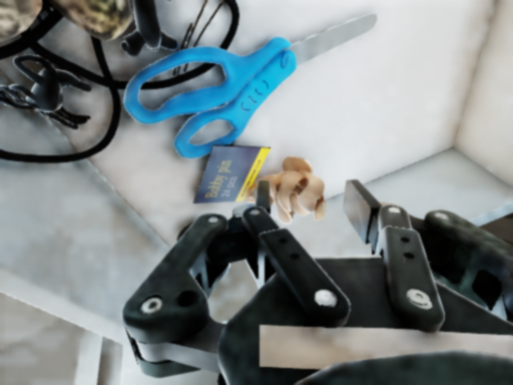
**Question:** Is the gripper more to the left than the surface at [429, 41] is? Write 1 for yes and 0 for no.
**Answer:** 1

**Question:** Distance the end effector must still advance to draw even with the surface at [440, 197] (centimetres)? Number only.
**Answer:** 3.2

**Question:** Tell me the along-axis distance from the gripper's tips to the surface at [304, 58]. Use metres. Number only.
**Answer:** 0.009

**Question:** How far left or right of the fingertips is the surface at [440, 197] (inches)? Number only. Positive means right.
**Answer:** +4.4

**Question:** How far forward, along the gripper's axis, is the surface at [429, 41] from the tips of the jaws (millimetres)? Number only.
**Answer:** 34

